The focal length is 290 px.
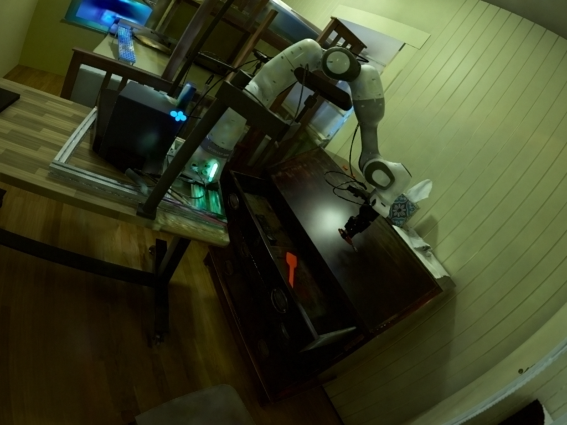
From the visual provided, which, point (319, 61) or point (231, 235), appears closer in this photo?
point (319, 61)

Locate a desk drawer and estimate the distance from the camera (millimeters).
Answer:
[239,281], 1525 millimeters

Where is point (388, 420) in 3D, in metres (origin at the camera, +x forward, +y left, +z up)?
(1.239, -0.596, -1.176)

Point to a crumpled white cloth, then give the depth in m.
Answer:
(416, 243), 1.183 m

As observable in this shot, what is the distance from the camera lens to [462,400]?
0.795 m

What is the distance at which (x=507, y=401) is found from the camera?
0.399 meters

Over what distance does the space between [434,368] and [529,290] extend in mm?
602

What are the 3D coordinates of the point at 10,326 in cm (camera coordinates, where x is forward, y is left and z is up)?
(76.8, 119.3, -49.8)

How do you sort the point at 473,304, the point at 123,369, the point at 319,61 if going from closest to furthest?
the point at 319,61 → the point at 123,369 → the point at 473,304

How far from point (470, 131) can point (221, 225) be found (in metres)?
1.296

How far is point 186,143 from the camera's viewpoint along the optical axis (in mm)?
673

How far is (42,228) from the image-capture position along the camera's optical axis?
47.90 inches

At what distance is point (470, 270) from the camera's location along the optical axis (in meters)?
1.140

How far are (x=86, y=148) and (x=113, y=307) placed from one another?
0.835m

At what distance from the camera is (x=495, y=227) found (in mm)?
1081

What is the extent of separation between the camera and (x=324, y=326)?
101.7 centimetres

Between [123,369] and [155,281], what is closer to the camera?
[123,369]

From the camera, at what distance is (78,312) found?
3.506 ft

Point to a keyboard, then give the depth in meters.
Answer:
[130, 56], 1.529 meters

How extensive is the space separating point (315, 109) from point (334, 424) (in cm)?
212.2
